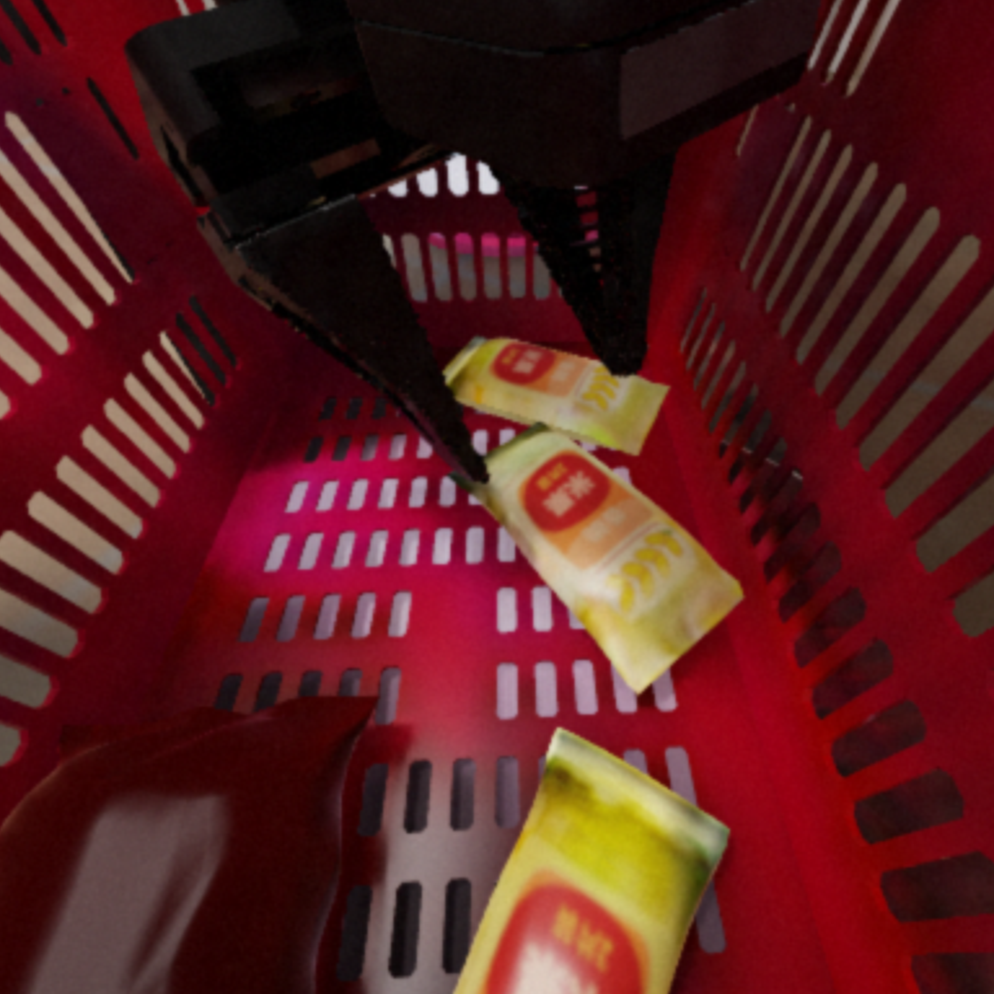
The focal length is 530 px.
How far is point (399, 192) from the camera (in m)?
0.369
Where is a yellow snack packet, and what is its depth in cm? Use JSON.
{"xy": [669, 601], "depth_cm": 15.0}
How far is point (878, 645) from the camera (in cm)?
17.2
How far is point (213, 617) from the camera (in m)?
0.168
